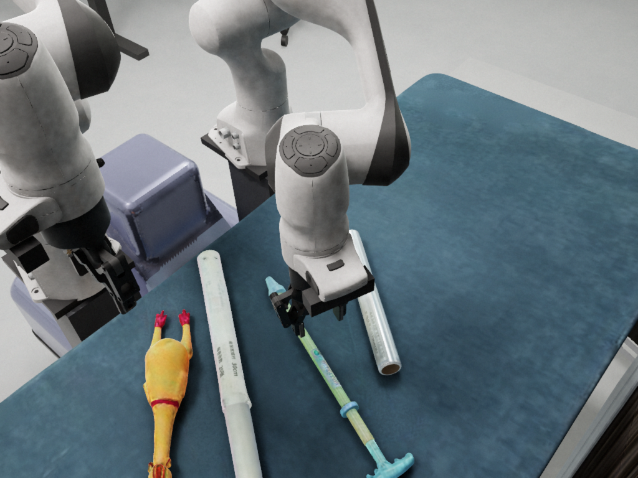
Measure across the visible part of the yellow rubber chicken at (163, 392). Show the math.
Physical size ≈ 6.6 cm
Edge pixels: (144, 389), (183, 396)
Size in pixels = √((183 − 144)² + (396 − 389)²) = 40 px
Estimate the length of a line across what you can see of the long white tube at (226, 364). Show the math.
Physical size ≈ 4.1 cm
Edge pixels: (216, 367), (241, 362)
Size in pixels = √((241 − 216)² + (367 − 362)²) = 25 px
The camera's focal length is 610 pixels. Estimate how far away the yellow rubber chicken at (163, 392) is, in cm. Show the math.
Depth = focal length × physical size ÷ size in pixels = 610 × 6.6 ÷ 40 = 100.7 cm
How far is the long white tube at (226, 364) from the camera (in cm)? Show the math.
Depth = focal length × physical size ÷ size in pixels = 610 × 4.1 ÷ 25 = 100.0 cm
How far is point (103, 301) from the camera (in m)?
1.15
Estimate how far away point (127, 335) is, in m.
1.07
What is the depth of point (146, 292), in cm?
141.5
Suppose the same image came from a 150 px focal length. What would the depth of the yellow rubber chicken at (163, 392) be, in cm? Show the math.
Depth = focal length × physical size ÷ size in pixels = 150 × 6.6 ÷ 40 = 24.8 cm
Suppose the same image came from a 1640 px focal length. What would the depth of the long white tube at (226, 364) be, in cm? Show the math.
Depth = focal length × physical size ÷ size in pixels = 1640 × 4.1 ÷ 25 = 269.0 cm
